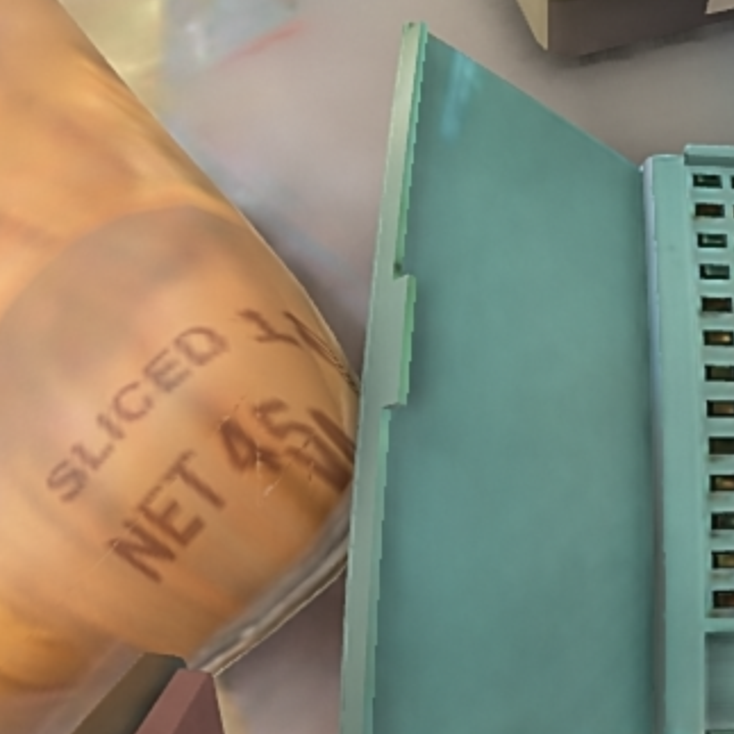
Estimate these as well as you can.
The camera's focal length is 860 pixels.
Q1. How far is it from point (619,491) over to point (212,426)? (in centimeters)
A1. 7.8 cm

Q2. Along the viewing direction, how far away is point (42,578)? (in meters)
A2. 0.098 m

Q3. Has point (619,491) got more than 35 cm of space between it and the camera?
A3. nope

